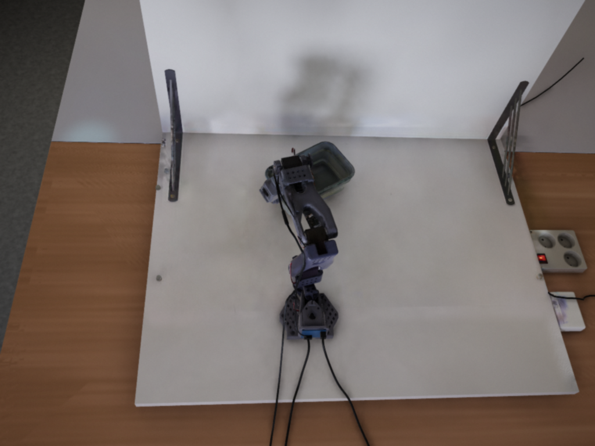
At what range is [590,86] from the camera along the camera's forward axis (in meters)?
1.492

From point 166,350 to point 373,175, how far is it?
0.582m

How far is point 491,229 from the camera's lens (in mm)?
1196

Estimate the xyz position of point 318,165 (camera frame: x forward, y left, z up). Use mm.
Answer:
(1218, -45, 127)

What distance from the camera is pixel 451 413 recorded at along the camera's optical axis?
0.999 metres

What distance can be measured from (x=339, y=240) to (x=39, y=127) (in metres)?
1.562

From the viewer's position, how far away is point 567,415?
1.016 meters

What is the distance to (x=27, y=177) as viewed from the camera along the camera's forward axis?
205.3 cm

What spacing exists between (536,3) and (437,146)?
38.5 cm

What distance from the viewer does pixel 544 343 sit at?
1.067 meters

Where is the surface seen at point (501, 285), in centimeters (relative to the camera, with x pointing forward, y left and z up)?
(112.6, -41.4, -12.7)

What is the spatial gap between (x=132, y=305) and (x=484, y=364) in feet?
2.195

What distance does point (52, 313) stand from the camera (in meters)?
1.028

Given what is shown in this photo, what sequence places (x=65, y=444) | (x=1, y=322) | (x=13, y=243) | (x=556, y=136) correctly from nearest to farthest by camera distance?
1. (x=65, y=444)
2. (x=556, y=136)
3. (x=1, y=322)
4. (x=13, y=243)

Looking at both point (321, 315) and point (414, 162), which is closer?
point (321, 315)

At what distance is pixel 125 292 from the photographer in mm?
1063

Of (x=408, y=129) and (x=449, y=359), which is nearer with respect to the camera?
(x=449, y=359)

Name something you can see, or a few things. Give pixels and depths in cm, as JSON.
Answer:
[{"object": "power strip", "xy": [560, 254], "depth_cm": 117.6}]
